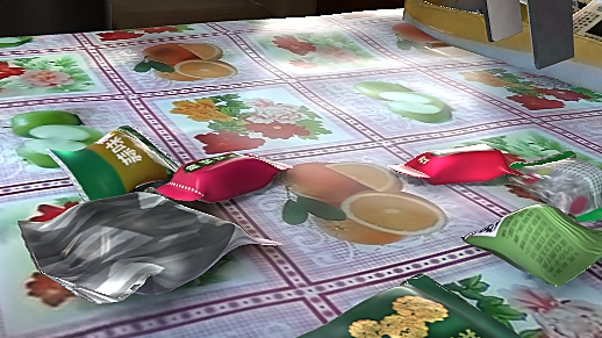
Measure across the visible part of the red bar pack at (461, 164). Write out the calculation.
Real size ≈ 5.8 cm
Endpoints: (401, 173), (507, 159)
Size in the image = √((507 - 401)² + (173 - 159)²) = 107 px
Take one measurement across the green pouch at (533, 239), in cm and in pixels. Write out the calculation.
Real size ≈ 3.1 cm
Endpoints: (519, 269), (551, 205)
Size in the image = √((551 - 519)² + (269 - 205)²) = 72 px
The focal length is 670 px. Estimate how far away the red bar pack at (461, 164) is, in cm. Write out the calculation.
Depth = focal length × real size / size in the image = 670 × 5.8 / 107 = 36.3 cm
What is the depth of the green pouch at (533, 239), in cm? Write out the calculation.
Depth = focal length × real size / size in the image = 670 × 3.1 / 72 = 28.8 cm
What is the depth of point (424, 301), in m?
0.25
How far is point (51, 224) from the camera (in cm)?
26.3
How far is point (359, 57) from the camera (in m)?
0.59
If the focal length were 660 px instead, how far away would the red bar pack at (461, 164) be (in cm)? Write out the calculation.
Depth = focal length × real size / size in the image = 660 × 5.8 / 107 = 35.8 cm
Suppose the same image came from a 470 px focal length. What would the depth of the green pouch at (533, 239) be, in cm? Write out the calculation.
Depth = focal length × real size / size in the image = 470 × 3.1 / 72 = 20.2 cm
